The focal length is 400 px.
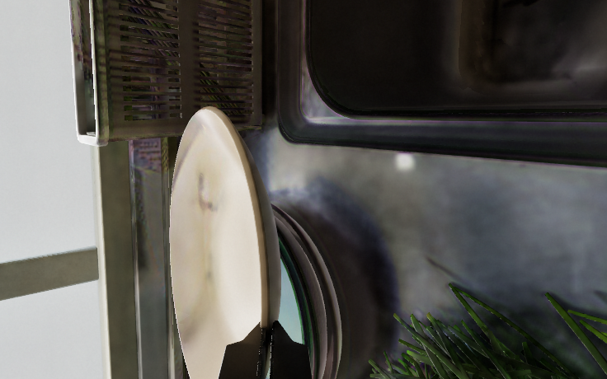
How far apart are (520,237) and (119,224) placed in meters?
0.376

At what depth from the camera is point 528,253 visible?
227mm

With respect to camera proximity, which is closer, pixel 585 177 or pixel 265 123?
pixel 585 177

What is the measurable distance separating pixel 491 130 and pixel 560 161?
1.72 inches

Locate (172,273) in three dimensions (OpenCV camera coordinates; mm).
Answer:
(-104, 67, 318)

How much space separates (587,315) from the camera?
20.7 cm

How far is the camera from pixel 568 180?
0.684ft

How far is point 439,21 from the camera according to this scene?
45.5 cm

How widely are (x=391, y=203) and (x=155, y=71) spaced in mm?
267

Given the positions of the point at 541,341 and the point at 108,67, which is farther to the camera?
the point at 108,67

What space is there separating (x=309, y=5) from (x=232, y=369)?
1.034 feet

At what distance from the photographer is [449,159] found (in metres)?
0.256

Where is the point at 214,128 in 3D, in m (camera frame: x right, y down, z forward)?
(-0.054, -0.037, 0.239)

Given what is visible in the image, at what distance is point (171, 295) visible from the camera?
0.453 m

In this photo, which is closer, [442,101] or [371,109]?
[371,109]

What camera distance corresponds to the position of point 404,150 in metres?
0.279

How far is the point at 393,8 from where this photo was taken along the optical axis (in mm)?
410
